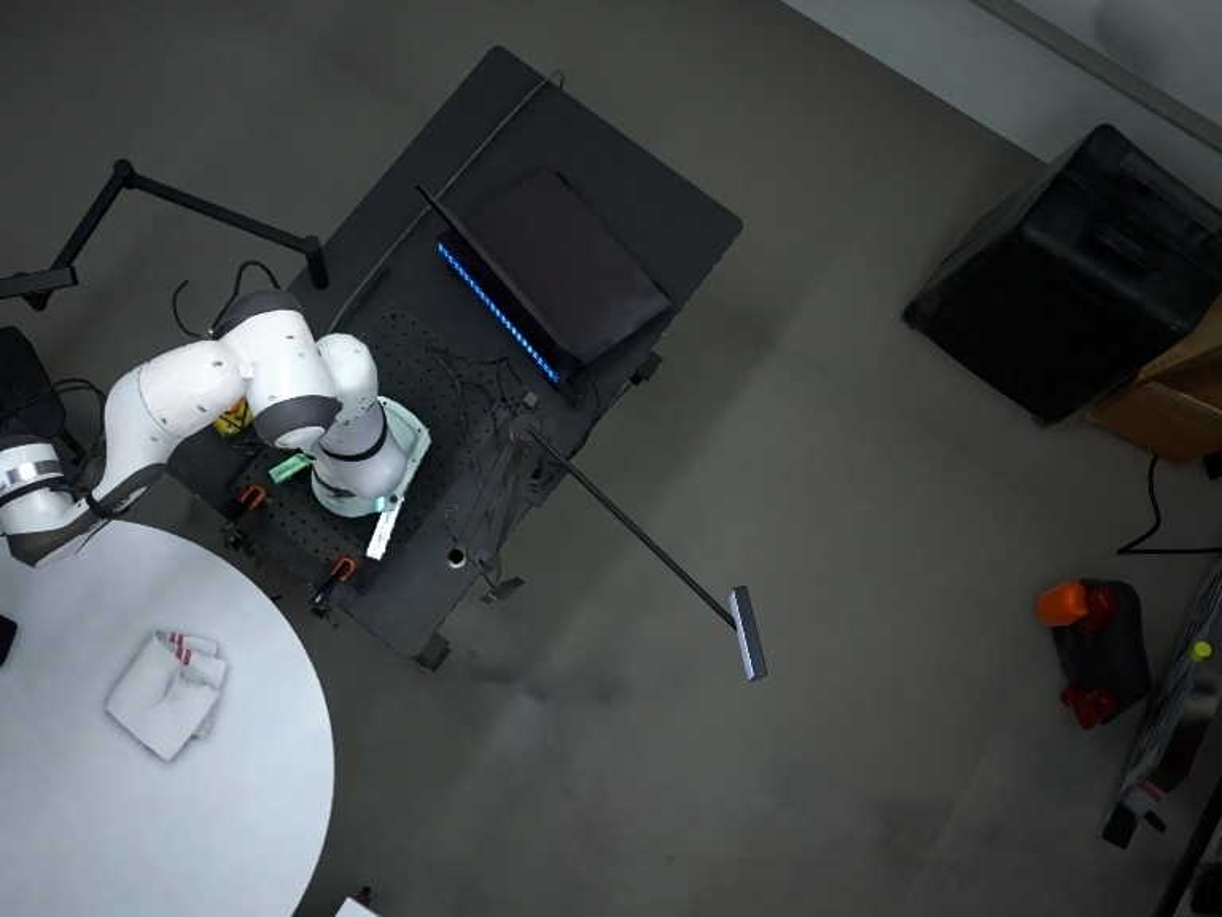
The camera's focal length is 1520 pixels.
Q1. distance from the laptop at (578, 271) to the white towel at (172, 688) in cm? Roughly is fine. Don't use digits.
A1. one hundred two centimetres

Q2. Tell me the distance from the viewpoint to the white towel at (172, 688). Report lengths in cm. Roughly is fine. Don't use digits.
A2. two hundred sixty-two centimetres

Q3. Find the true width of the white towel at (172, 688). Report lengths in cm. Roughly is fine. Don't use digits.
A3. sixteen centimetres

